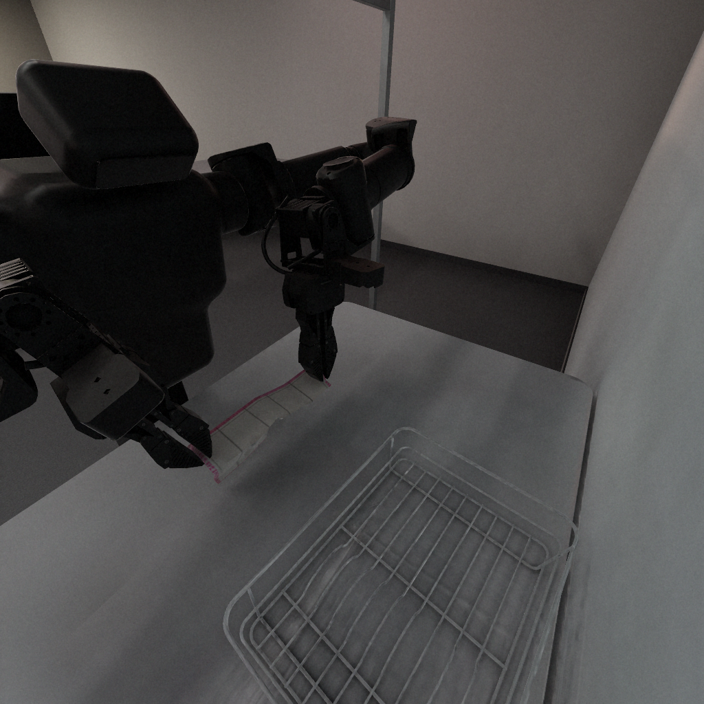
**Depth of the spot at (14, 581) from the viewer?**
52.4cm

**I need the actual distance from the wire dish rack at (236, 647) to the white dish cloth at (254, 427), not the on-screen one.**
25.3cm

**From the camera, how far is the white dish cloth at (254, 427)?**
52.1cm

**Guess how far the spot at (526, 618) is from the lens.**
49.6cm

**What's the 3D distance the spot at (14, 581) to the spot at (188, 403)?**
39.3cm

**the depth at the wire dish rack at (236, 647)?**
39.0cm

